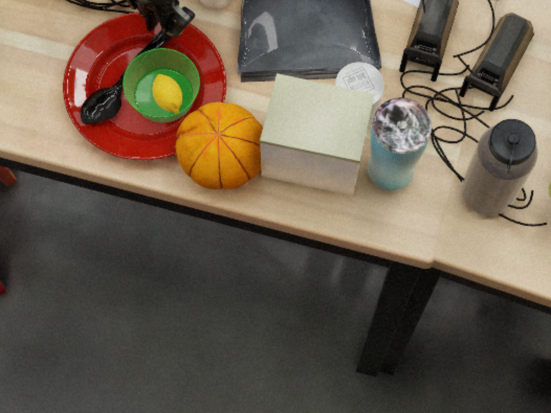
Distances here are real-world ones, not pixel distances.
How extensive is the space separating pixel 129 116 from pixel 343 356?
1053mm

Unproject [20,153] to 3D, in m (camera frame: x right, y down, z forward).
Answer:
(-0.401, -0.084, 1.886)

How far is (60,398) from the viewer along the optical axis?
272.2cm

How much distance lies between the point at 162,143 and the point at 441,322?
3.702 feet

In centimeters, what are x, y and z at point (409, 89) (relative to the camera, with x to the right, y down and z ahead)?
(21.8, -19.2, 192.3)

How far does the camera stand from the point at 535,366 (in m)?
2.730

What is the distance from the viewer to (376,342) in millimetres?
2415

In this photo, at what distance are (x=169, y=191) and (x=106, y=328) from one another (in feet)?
3.254

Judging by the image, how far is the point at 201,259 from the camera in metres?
2.832

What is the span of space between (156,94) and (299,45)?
0.820ft

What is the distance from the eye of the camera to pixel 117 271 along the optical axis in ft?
9.269

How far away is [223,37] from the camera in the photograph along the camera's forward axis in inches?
76.92

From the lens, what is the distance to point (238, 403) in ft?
8.898

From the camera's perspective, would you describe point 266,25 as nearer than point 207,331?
Yes

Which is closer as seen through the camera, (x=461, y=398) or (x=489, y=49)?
(x=489, y=49)

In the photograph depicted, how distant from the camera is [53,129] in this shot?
189.9 centimetres
